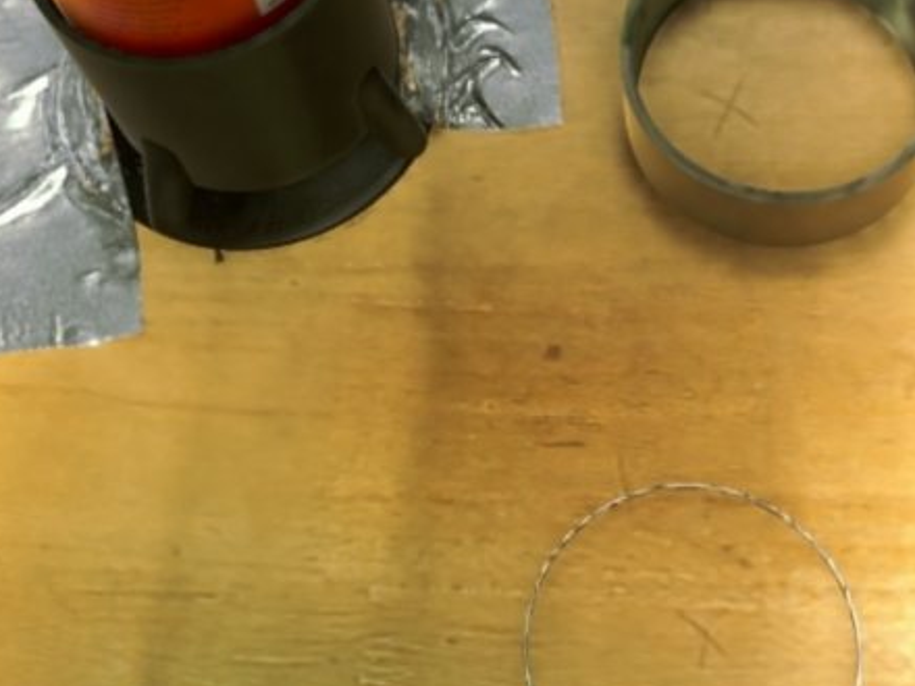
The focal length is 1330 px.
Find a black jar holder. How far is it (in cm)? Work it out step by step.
Pixel: (327, 80)
Edge pixels: (104, 111), (394, 21)
Size in pixels = √((394 - 104)² + (111 - 21)²) = 304 px
Actual size ≈ 7.6 cm
Depth = focal length · actual size / size in pixels = 1330 · 7.6 / 304 = 33.2 cm
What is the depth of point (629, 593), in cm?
32.1
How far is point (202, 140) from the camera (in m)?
0.324
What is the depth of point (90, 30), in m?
0.298
